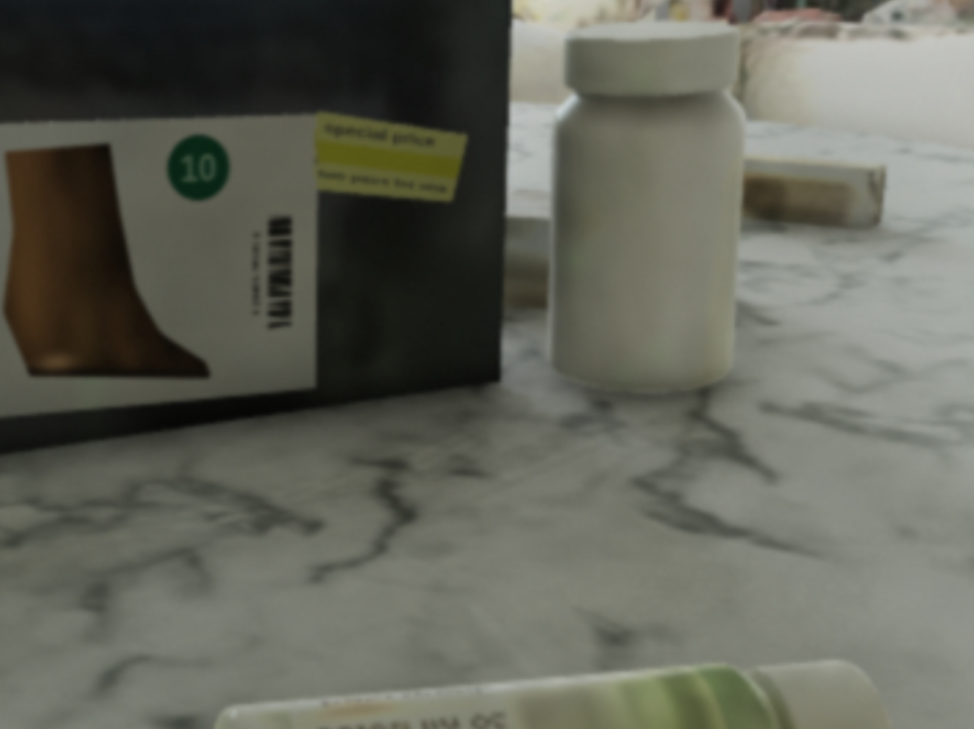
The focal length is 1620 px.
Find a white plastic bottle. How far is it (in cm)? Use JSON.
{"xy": [636, 328], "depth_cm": 44.1}
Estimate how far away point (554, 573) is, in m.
0.333
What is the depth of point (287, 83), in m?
0.412
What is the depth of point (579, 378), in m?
0.455
